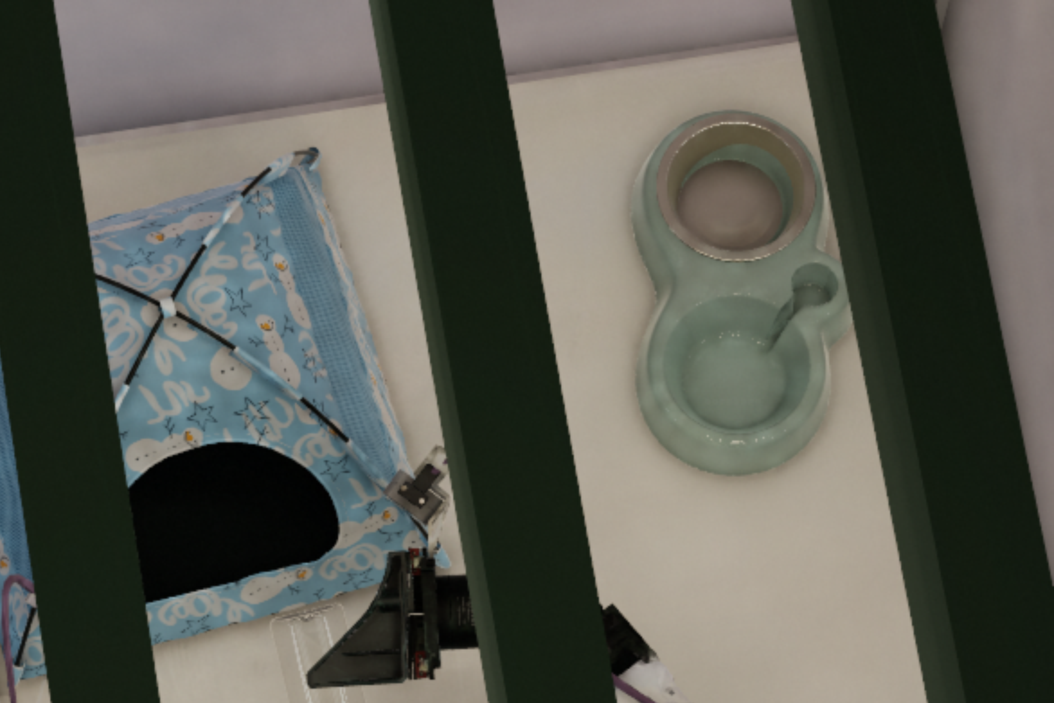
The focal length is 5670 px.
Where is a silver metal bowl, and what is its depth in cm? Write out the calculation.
Position in the image: (716, 204)
Opposite edges: (656, 187), (816, 187)
Apparent span = 816 - 656 = 160 px
Actual span ~ 13.2 cm
Distance = focal length * actual span / apparent span = 5670 * 13.2 / 160 = 467.8 cm
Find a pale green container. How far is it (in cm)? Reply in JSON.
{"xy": [752, 373], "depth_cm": 469.8}
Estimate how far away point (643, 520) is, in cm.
467.6
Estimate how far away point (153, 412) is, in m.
4.472
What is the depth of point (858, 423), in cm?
469.4
